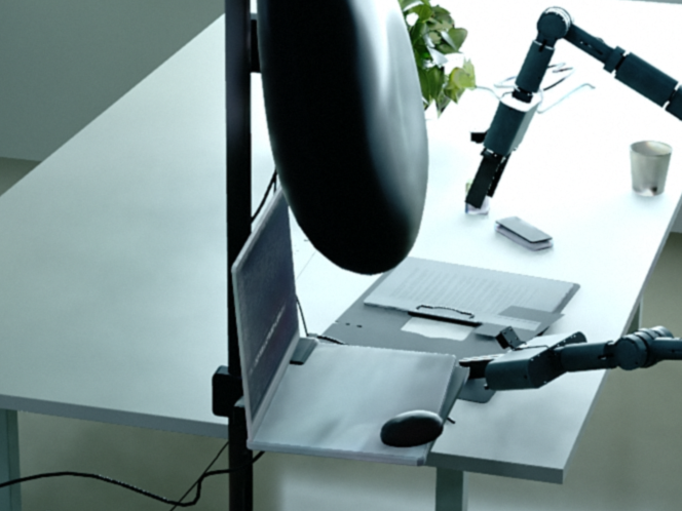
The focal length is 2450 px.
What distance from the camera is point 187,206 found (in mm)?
4459

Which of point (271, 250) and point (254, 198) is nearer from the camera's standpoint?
point (271, 250)

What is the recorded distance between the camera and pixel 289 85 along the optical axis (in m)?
3.050

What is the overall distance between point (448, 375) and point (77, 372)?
64.0cm

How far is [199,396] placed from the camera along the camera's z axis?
373.4 cm

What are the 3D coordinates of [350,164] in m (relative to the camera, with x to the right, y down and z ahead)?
(0.012, -0.114, 3.067)

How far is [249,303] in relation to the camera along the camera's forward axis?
10.718 feet

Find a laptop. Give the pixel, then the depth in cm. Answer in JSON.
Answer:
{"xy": [383, 387], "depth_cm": 345.6}

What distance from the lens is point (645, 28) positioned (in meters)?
5.494

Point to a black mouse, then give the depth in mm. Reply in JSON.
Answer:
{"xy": [407, 436], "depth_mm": 3268}

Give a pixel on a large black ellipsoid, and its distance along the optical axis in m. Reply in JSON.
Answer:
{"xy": [363, 146], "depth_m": 3.085}

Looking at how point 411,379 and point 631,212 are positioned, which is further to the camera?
point 631,212

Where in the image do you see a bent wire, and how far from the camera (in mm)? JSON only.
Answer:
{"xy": [562, 65], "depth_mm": 5213}

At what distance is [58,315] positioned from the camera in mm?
4006

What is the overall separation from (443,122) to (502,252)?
679 millimetres

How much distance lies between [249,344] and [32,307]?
86.3 centimetres

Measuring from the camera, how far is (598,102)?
502.3cm

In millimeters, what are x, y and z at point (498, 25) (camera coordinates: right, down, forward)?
(354, -518, 5503)

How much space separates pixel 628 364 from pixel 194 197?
1184 millimetres

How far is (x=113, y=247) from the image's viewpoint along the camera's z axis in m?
4.275

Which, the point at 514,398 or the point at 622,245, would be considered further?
the point at 622,245
